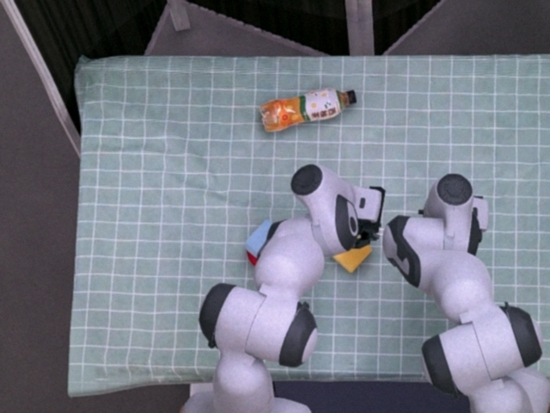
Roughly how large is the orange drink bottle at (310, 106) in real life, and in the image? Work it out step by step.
Real size ≈ 19.1 cm
Opposite edges: (262, 118), (348, 98)
Apparent size = √((348 - 262)² + (118 - 98)²) = 88 px
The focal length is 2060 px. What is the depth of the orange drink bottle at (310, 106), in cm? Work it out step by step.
Distance = focal length · real size / apparent size = 2060 · 19.1 / 88 = 447.1 cm
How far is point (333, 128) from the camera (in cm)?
447.5
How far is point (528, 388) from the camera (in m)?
3.911
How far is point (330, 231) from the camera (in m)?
4.001
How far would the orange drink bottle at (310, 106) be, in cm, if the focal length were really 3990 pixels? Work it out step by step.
Distance = focal length · real size / apparent size = 3990 · 19.1 / 88 = 866.0 cm
